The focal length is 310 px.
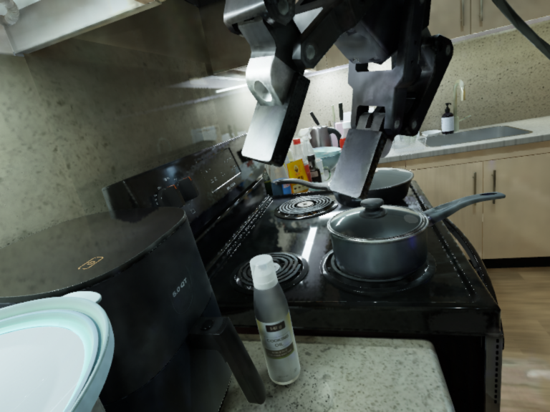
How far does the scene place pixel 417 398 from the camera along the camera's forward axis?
1.414 ft

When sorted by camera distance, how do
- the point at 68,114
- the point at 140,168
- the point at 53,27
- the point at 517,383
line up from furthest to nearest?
the point at 517,383 > the point at 140,168 > the point at 68,114 > the point at 53,27

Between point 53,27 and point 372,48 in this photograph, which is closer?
point 372,48

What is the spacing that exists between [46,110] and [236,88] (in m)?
1.012

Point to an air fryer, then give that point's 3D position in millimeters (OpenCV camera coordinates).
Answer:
(196, 376), at (-104, 225, 399)

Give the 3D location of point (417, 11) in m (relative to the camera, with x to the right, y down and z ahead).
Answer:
(0.066, -0.090, 0.146)

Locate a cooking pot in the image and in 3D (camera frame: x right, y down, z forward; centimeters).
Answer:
[381, 264], at (19.6, 10.8, 58.0)

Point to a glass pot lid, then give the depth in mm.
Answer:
[358, 224], 613 mm

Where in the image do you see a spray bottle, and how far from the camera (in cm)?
(282, 354), 46.5 cm

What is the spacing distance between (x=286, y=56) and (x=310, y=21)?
0.024 metres

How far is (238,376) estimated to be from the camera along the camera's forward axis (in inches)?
15.85

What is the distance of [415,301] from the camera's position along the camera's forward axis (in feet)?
1.782

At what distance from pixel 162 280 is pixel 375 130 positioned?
298 millimetres

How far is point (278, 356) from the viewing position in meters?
0.465

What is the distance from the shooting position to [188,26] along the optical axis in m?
1.060

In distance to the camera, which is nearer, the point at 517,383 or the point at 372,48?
the point at 372,48

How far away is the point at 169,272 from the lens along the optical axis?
0.375 meters

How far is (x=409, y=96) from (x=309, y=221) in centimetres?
80.7

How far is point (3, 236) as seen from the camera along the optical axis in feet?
1.478

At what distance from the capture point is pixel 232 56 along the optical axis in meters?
1.176

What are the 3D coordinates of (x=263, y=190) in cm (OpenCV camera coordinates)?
(-5.2, -6.4, 128.1)
